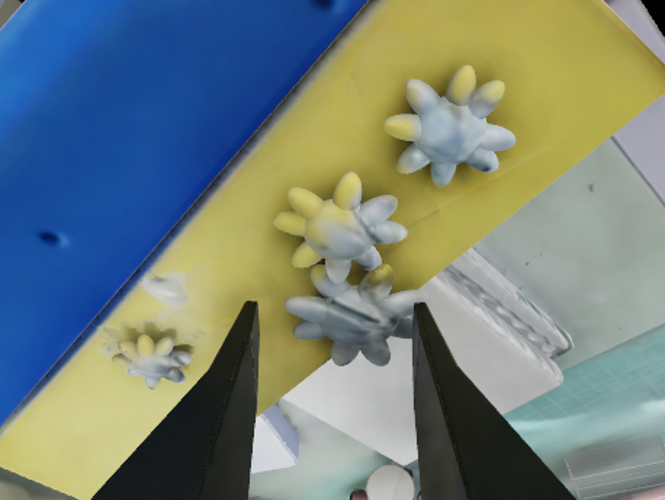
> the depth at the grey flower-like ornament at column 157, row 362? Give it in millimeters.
about 172 millimeters
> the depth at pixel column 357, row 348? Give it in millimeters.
about 166 millimeters
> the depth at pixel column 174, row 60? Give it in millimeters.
about 119 millimeters
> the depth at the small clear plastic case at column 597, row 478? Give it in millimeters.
about 322 millimeters
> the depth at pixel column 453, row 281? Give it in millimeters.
about 239 millimeters
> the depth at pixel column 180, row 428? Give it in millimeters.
about 114 millimeters
